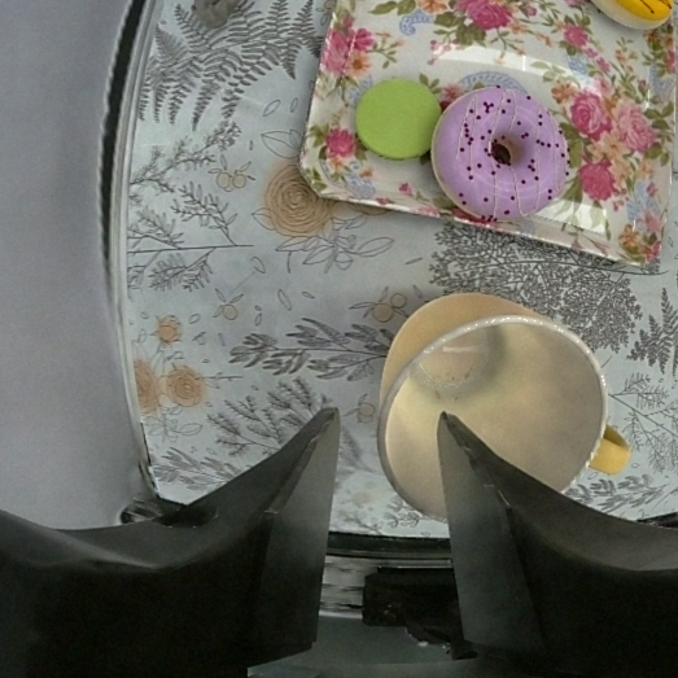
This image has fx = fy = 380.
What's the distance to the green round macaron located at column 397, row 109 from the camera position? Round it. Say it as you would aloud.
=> Eighteen centimetres
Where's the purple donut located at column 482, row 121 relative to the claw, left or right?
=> Right
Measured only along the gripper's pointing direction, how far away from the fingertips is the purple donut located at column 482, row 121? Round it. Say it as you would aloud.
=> Eleven centimetres
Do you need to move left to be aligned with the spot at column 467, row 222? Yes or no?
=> No
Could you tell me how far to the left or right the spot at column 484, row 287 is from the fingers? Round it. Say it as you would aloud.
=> Right five centimetres
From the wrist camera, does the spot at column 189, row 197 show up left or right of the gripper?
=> Left
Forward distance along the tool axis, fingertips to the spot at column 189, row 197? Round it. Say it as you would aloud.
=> Twelve centimetres
